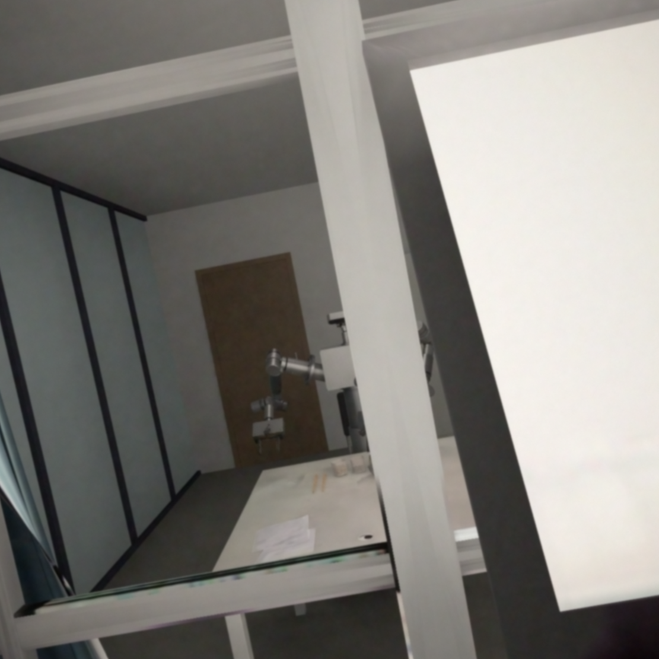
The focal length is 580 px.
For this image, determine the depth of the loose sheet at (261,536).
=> The depth is 2.1 m.
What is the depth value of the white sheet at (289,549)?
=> Roughly 1.9 m from the viewpoint.
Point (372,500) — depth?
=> Estimated at 2.2 m.
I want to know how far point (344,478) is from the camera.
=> About 2.6 m from the camera.
